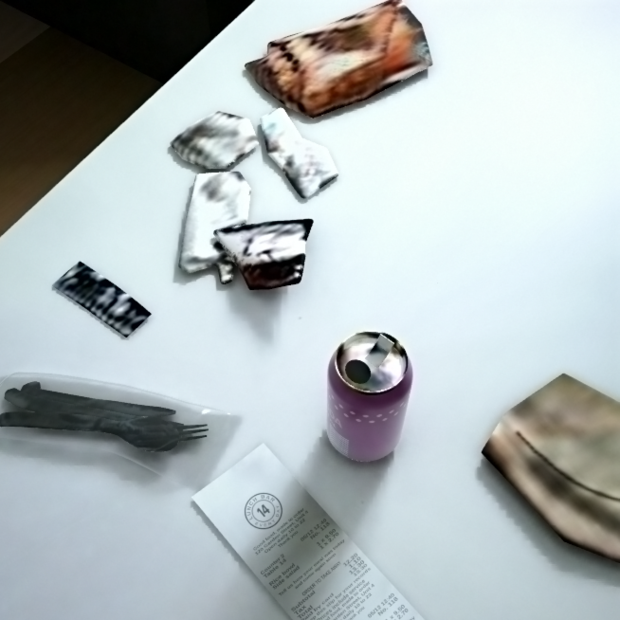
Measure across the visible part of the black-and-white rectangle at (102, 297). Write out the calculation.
Physical size ≈ 3.9 cm
Edges: (92, 313), (113, 283)
Size in the image = √((113 - 92)² + (313 - 283)²) = 37 px
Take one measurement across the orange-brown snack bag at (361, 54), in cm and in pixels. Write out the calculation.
Physical size ≈ 21.3 cm
Edges: (265, 90), (424, 31)
Size in the image = √((424 - 265)² + (90 - 31)²) = 170 px
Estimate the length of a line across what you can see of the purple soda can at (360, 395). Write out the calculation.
Physical size ≈ 6.3 cm
Edges: (327, 395), (409, 396)
Size in the image = √((409 - 327)² + (396 - 395)²) = 82 px
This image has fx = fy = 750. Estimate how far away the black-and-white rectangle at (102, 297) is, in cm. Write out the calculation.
Depth = focal length × physical size / size in the image = 750 × 3.9 / 37 = 79.1 cm
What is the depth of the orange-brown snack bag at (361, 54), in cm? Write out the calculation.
Depth = focal length × physical size / size in the image = 750 × 21.3 / 170 = 94.0 cm
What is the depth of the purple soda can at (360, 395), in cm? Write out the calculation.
Depth = focal length × physical size / size in the image = 750 × 6.3 / 82 = 57.6 cm
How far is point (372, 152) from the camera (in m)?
0.842
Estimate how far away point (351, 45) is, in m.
0.910
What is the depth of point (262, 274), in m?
0.734
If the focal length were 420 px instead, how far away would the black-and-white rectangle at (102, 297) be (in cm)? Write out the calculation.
Depth = focal length × physical size / size in the image = 420 × 3.9 / 37 = 44.3 cm
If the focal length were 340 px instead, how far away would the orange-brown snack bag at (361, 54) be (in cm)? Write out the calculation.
Depth = focal length × physical size / size in the image = 340 × 21.3 / 170 = 42.6 cm
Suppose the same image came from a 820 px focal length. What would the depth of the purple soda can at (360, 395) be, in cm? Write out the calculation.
Depth = focal length × physical size / size in the image = 820 × 6.3 / 82 = 63.0 cm
